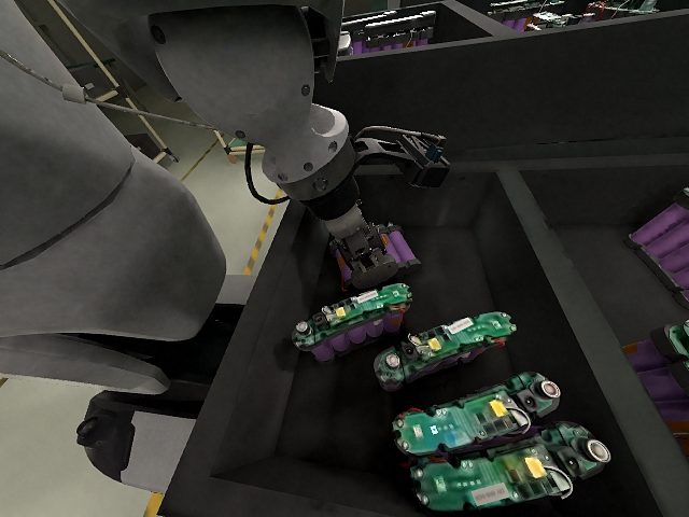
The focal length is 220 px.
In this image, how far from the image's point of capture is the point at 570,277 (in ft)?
0.601

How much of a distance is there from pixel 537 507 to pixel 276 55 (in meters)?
0.346

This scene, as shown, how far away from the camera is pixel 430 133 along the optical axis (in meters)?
0.301

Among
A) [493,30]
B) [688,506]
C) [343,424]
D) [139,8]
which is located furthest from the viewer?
[493,30]

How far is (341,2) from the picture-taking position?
88 mm

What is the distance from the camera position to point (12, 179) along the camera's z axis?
12.7cm

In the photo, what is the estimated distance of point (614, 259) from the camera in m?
0.290

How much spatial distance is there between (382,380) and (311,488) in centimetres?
7.9

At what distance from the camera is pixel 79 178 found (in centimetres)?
15.4

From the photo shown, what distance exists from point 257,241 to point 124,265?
1.308 meters

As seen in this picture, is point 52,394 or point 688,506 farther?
point 52,394

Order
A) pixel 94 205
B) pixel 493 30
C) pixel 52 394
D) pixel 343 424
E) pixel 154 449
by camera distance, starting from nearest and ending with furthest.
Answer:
pixel 94 205 → pixel 343 424 → pixel 493 30 → pixel 154 449 → pixel 52 394

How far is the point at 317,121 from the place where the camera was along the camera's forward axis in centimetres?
17.9

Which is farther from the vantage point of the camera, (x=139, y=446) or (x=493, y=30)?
(x=139, y=446)

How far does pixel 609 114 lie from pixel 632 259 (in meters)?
0.187

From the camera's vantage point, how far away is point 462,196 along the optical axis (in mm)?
313

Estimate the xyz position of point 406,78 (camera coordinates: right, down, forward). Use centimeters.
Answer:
(7.3, -21.3, 25.6)

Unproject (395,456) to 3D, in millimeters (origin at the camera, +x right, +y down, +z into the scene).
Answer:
(48, 185, 202)

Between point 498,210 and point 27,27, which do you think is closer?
point 27,27

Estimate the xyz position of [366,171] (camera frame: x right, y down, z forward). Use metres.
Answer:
(0.032, -0.124, 0.310)

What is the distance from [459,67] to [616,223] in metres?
0.327

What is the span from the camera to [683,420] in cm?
15.3

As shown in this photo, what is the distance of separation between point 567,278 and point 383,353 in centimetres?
16.8
